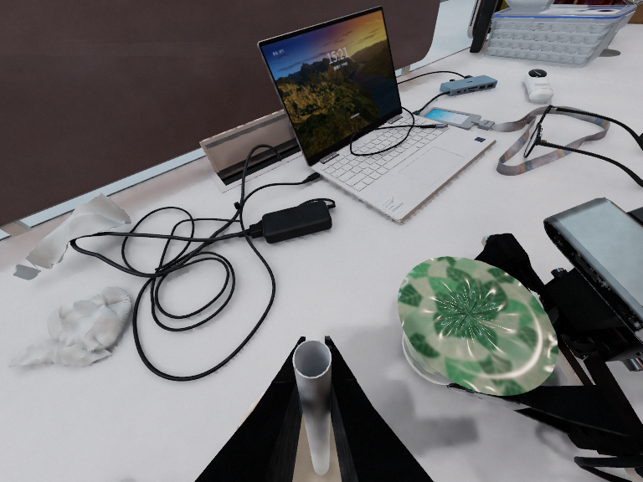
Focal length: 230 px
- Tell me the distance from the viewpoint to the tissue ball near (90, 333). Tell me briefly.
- I'd estimate 25.3 centimetres.
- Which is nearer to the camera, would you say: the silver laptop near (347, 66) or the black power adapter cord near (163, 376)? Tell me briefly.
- The black power adapter cord is closest.
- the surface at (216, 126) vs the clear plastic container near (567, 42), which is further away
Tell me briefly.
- The clear plastic container near (567, 42) sits farther back.
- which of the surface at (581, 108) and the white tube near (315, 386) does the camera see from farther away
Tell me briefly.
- Looks like the surface at (581, 108).
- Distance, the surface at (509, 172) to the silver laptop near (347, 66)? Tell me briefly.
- They're about 34.6 centimetres apart.
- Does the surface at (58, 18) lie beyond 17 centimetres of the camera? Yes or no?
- Yes
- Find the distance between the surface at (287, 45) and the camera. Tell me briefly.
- Approximately 36.9 centimetres.
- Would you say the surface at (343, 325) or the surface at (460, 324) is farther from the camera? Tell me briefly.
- The surface at (343, 325) is the more distant one.
